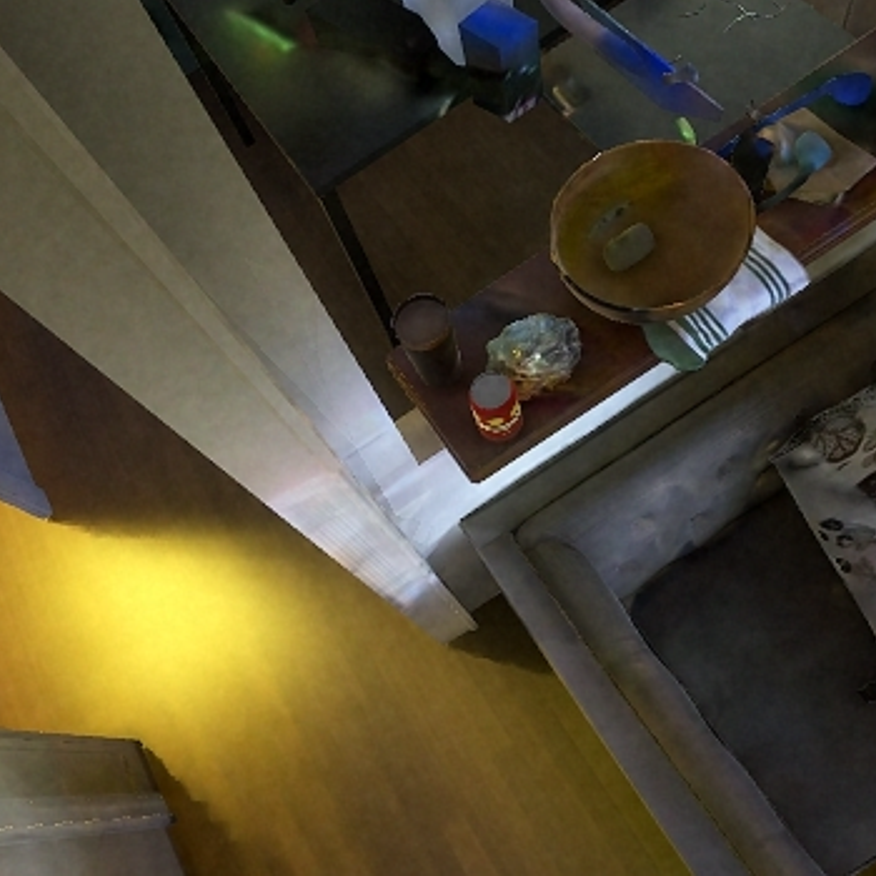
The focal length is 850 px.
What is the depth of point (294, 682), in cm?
230.5
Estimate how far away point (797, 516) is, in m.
1.689
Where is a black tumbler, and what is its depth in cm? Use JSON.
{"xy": [431, 314], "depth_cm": 118.9}
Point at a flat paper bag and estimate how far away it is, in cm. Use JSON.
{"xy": [852, 156], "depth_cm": 126.3}
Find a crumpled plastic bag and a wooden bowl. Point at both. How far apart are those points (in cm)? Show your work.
Crumpled plastic bag: pixel (544, 361), depth ≈ 121.2 cm
Wooden bowl: pixel (609, 251), depth ≈ 125.9 cm
Offset in the image plane ≈ 19.9 cm
Depth offset = 125.9 − 121.2 = 4.7 cm
Straight-line distance = √(offset in the image plane² + depth offset²) = √(19.9² + 4.7²) = 20.4 cm
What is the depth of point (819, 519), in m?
1.524
